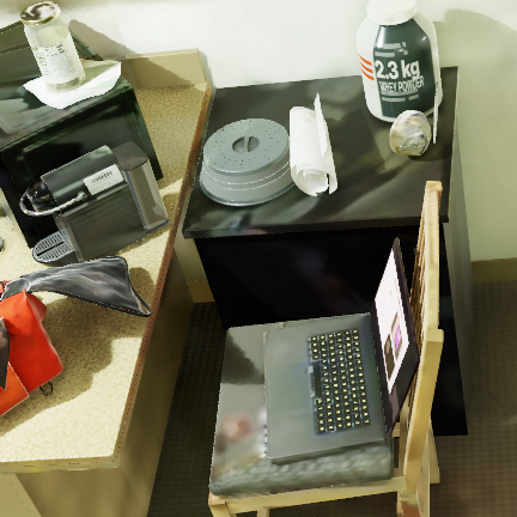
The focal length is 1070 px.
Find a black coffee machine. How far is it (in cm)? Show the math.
Position in the image: (97, 213)
Edges: (68, 162), (112, 253)
Apparent span = sqrt((112 - 68)**2 + (253 - 162)**2) = 101 px
True span ~ 23.6 cm
Distance = focal length * true span / apparent span = 1070 * 23.6 / 101 = 250.0 cm
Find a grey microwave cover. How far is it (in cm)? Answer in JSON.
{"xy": [223, 165], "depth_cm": 254.0}
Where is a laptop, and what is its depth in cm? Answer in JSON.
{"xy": [316, 399], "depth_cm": 229.0}
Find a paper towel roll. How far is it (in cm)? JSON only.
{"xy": [302, 135], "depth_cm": 257.8}
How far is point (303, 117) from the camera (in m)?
2.648
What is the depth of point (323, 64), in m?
2.899
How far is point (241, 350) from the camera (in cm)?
245.4
